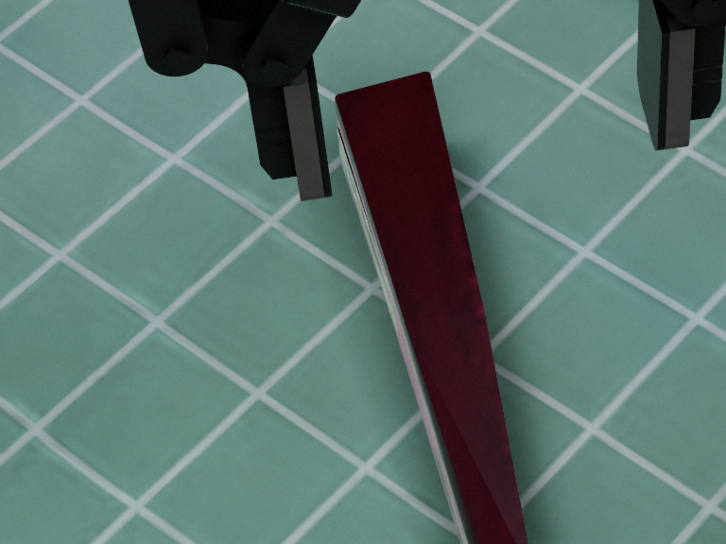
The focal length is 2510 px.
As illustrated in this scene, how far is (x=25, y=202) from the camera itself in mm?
720

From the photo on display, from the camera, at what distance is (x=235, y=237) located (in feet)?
2.317

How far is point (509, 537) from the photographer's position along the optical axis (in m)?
0.611

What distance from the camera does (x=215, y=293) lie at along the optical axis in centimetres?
69.4

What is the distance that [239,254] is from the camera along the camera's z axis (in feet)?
2.304

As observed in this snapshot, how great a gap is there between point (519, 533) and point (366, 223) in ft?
0.378

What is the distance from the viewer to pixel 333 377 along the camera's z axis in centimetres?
67.4

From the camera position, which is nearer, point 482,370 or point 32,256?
point 482,370

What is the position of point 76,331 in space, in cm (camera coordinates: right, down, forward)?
(-7.9, 1.6, 68.9)

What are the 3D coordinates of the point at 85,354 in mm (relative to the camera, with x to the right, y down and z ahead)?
(-75, 23, 684)

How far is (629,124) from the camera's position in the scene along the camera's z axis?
721 mm

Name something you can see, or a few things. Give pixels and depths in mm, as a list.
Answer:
- long dark red bar (399, 144): 687 mm

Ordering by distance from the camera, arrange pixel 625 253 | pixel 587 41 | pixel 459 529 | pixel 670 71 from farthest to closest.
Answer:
pixel 587 41
pixel 625 253
pixel 459 529
pixel 670 71

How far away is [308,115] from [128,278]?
0.215 m

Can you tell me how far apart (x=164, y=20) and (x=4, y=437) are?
0.227 meters

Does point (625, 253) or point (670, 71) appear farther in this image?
point (625, 253)

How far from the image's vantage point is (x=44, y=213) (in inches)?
28.23

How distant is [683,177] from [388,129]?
86 mm
